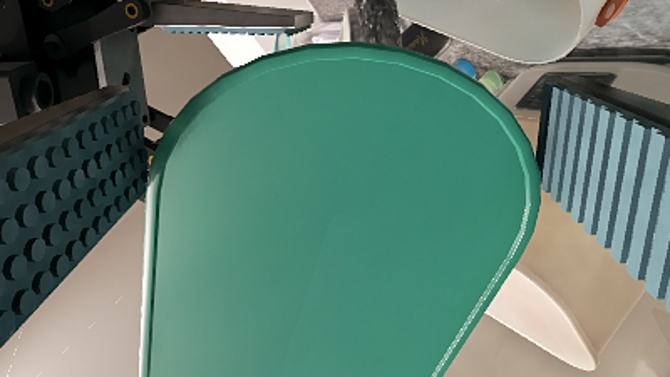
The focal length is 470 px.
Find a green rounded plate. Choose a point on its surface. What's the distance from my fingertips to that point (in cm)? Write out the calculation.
Where the fingertips would meet: at (340, 119), depth ≈ 11.2 cm
Green rounded plate: at (304, 253), depth ≈ 11.1 cm
Forward = object depth − fingertip depth = 11.1 − 11.2 = -0.1 cm
Right of the fingertips ≈ -0.9 cm
Down from the fingertips ≈ 3.2 cm
Distance = √(forward² + right² + down²) = √((-0.1)² + (-0.9)² + 3.2²) = 3.3 cm
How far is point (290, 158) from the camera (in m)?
0.096
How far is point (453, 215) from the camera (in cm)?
10.5
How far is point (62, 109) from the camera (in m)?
0.079
